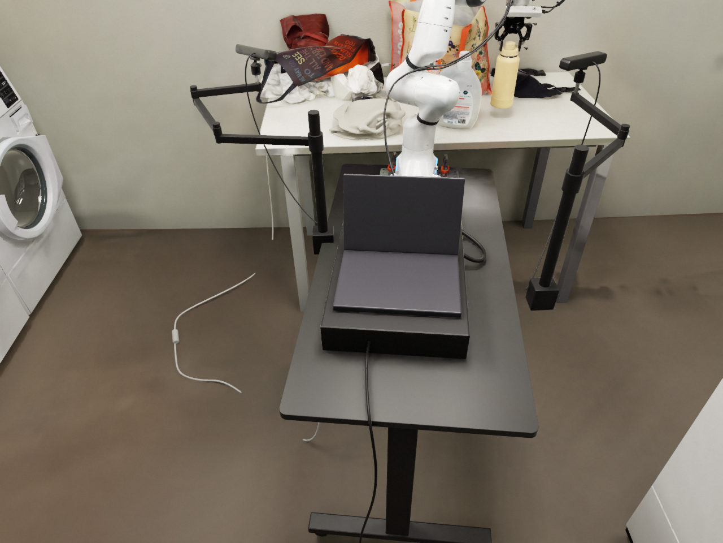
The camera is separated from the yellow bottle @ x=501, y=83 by 220 cm.
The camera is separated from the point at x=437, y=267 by 148 cm.
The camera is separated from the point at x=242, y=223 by 330 cm.
